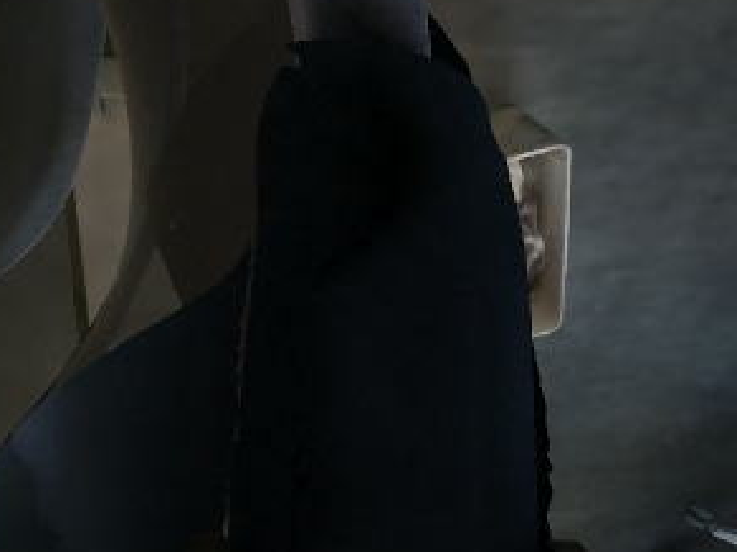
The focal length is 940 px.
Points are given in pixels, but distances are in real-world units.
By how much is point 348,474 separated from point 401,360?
2.1cm

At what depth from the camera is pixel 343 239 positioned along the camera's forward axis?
18.2cm

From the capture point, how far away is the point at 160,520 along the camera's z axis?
8.98 inches

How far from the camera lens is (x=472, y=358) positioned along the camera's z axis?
0.16 metres

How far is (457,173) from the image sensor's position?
167 mm

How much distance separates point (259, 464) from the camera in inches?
6.13

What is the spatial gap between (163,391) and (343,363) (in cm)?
8.6

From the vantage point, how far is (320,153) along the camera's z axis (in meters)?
0.19

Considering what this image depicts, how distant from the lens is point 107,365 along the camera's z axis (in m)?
0.24

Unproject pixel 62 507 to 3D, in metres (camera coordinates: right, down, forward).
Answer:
(-0.087, 0.066, 0.255)

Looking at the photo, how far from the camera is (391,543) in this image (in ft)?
0.48

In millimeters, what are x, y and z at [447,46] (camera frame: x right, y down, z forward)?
(17, -50, 218)

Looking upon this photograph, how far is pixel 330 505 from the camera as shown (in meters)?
0.15

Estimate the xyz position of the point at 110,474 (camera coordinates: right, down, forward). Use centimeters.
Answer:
(-6.9, 5.3, 24.0)
